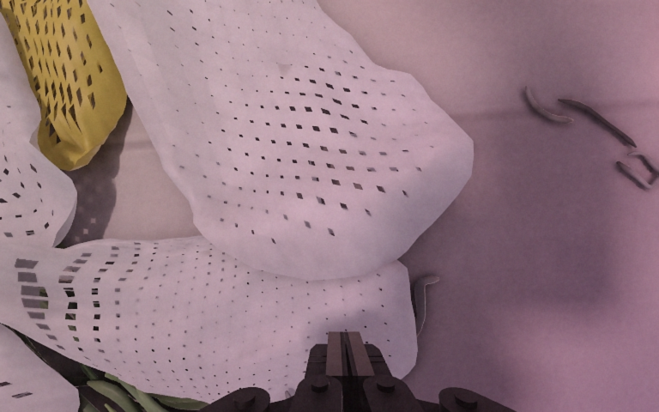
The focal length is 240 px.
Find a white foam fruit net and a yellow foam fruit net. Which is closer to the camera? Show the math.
White foam fruit net: at (123, 23), depth ~ 16.6 cm
Yellow foam fruit net: at (100, 124), depth ~ 19.6 cm
Comparison: 16.6 < 19.6
Closer to the camera: white foam fruit net
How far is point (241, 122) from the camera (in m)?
0.189
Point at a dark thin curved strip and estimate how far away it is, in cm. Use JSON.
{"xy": [649, 160], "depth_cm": 21.0}
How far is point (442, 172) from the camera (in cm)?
16.1
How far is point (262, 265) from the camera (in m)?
0.167
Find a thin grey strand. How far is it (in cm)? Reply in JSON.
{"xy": [421, 299], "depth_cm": 20.7}
